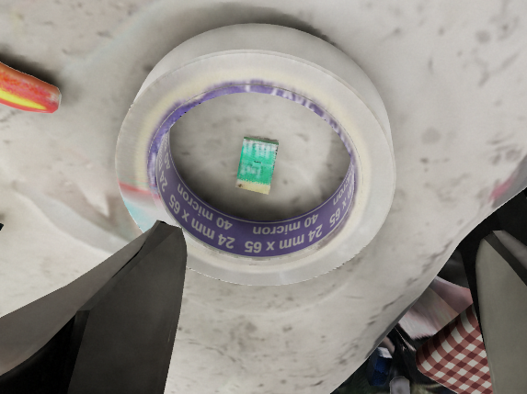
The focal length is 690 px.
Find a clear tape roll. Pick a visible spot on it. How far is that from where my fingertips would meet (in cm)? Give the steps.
Where the fingertips would meet: pixel (326, 223), depth ~ 14.1 cm
Clear tape roll: pixel (228, 67), depth ~ 22.6 cm
Ahead = object depth - fingertip depth = 22.6 - 14.1 = 8.5 cm
Right of the fingertips ~ -2.8 cm
Down from the fingertips ~ -4.5 cm
Distance = sqrt(ahead**2 + right**2 + down**2) = sqrt(8.5**2 + (-2.8)**2 + (-4.5)**2) = 10.0 cm
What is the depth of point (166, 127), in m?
0.238
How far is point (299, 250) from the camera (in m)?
0.267
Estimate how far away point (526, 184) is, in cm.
28.0
